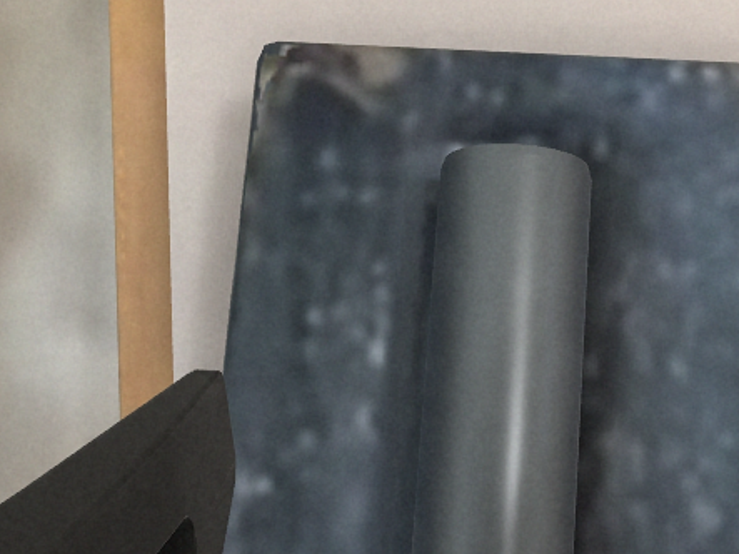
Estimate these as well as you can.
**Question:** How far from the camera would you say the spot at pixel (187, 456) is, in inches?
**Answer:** Looks like 4.1in.

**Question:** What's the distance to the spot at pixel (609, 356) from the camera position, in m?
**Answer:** It's roughly 0.182m from the lens.

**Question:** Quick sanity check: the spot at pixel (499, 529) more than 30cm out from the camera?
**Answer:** No.

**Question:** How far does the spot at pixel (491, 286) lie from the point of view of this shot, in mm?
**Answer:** The spot at pixel (491, 286) sits about 162mm away.

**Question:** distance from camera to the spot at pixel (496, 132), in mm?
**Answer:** 192mm or so.

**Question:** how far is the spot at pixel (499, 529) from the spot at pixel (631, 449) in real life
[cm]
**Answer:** Looks like 3.4cm.

